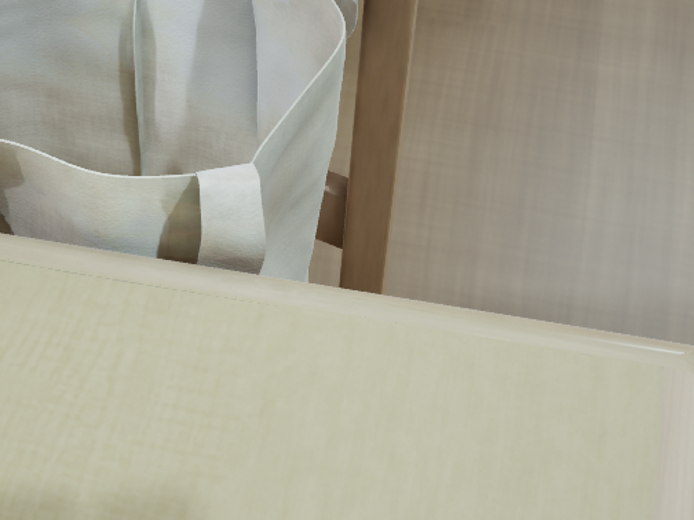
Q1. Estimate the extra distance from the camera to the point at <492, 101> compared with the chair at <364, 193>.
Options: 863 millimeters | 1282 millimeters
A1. 863 millimeters

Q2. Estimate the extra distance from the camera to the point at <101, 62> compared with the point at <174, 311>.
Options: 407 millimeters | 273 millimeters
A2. 273 millimeters

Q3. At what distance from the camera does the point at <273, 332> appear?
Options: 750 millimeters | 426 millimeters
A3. 750 millimeters

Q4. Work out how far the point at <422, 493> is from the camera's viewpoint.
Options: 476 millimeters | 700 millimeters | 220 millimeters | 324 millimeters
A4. 700 millimeters

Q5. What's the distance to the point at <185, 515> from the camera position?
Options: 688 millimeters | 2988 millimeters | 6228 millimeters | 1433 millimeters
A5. 688 millimeters

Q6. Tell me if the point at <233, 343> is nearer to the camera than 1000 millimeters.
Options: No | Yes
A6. Yes

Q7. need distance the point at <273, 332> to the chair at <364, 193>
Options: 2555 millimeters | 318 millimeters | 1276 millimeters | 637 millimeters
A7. 318 millimeters

